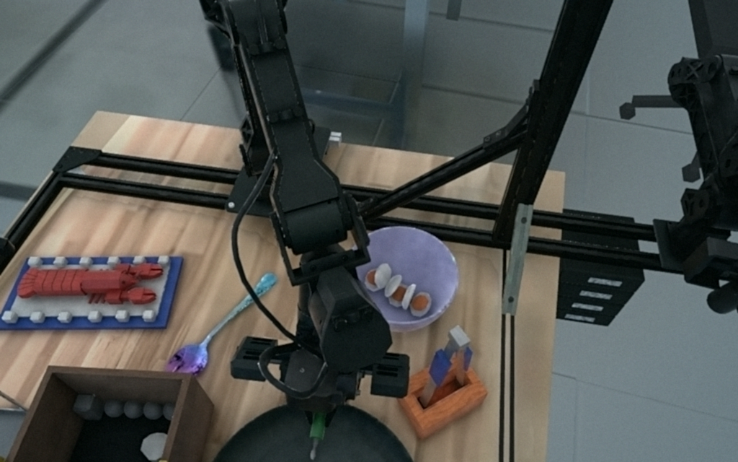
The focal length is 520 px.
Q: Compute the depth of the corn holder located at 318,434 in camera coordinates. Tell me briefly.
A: It's about 56.9 centimetres away.
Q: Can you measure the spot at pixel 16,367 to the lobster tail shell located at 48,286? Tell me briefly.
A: Straight line: 11.0 centimetres.
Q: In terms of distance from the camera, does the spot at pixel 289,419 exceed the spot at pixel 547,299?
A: no
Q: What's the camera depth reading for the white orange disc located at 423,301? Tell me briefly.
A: Approximately 70.0 centimetres.
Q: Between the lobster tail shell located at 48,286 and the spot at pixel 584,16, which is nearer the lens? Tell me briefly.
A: The spot at pixel 584,16 is in front.
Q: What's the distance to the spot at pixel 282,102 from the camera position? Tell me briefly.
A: It's about 45.3 centimetres away.
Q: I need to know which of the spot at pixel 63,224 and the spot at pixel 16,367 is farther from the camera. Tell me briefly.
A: That would be the spot at pixel 63,224.
